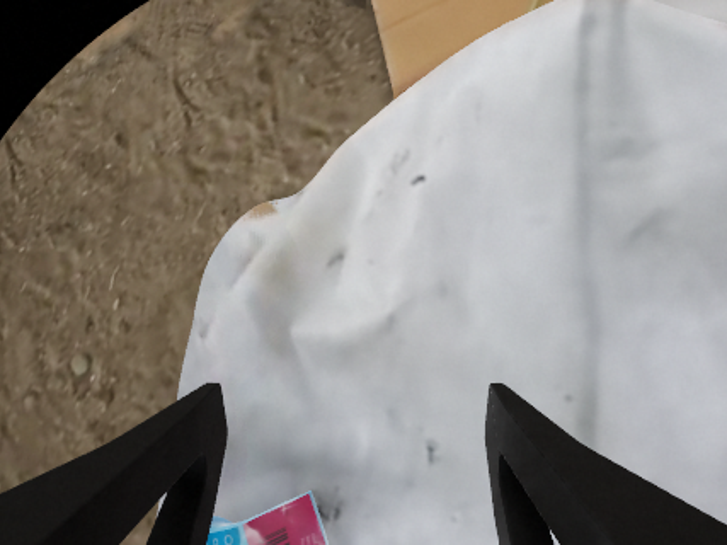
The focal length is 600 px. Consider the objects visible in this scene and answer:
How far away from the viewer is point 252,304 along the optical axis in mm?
340

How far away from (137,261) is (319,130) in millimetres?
182

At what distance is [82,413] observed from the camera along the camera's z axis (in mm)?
471

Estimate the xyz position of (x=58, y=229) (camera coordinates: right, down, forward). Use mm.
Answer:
(-266, -38, 532)

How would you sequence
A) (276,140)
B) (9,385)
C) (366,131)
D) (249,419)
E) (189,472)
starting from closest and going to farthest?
(189,472)
(366,131)
(249,419)
(276,140)
(9,385)

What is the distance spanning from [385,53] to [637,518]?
43.0cm

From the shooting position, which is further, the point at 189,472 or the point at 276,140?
the point at 276,140

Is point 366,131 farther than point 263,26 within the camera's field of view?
No

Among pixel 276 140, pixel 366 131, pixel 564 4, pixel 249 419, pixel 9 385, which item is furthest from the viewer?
pixel 9 385

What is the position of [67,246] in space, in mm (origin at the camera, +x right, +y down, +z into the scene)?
(-254, -23, 523)

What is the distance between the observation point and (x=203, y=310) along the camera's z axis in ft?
1.189

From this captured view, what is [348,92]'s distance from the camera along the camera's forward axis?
46.1 centimetres

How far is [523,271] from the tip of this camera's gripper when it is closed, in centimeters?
15.7

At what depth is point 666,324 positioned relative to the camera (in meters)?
0.228

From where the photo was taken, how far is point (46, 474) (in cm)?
7.9

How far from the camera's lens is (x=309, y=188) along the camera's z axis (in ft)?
1.015

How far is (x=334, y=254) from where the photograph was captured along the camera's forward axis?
0.308 m

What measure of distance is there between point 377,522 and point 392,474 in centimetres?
2.9

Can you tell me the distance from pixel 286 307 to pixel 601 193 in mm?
174

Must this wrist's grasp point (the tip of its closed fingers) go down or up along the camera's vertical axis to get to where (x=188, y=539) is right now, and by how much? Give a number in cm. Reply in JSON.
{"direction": "down", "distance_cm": 1.8}

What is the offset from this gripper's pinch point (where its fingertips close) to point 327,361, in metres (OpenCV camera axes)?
(-0.018, 0.020, 0.198)

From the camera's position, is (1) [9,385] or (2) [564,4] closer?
(2) [564,4]

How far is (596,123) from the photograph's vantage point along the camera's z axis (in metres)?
0.224

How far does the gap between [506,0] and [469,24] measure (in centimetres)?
3.0

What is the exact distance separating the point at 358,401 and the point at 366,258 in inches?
3.05

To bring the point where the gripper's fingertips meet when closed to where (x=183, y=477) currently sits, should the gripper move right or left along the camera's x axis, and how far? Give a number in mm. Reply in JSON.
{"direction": "left", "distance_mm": 32}

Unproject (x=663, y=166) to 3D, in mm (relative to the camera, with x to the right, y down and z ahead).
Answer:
(107, -38, 211)
